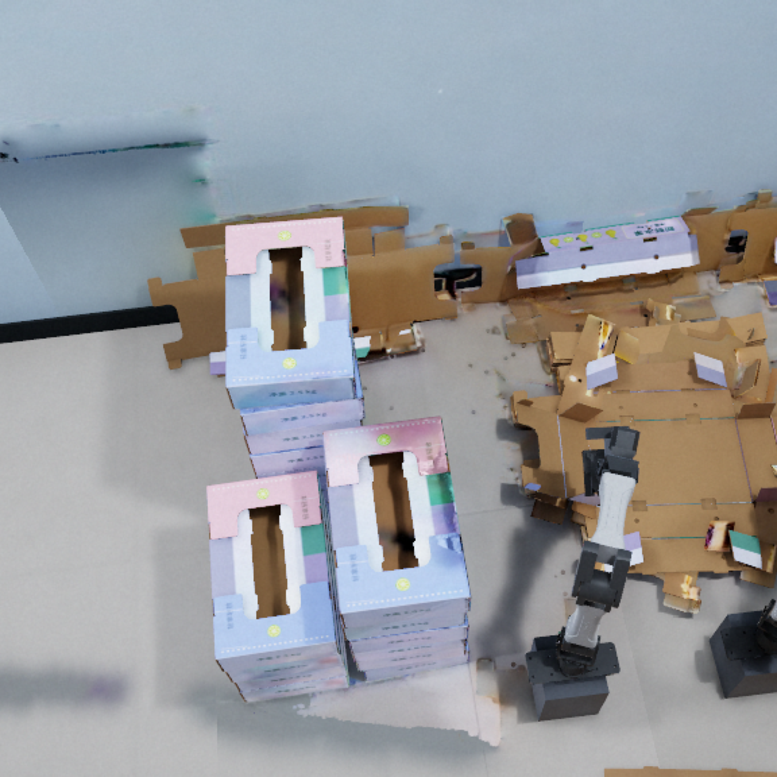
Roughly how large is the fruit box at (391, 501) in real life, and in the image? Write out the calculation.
Actual size: about 40.7 cm
Edges: (381, 423), (407, 620)
Apparent size = sqrt((407 - 381)^2 + (620 - 423)^2) = 199 px
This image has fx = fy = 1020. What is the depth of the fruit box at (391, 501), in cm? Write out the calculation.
Distance = focal length * actual size / apparent size = 1020 * 40.7 / 199 = 208.6 cm
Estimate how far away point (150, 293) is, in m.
2.795
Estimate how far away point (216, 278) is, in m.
2.809
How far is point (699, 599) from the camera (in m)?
2.451
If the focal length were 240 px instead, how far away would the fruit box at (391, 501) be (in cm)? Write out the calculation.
Distance = focal length * actual size / apparent size = 240 * 40.7 / 199 = 49.1 cm
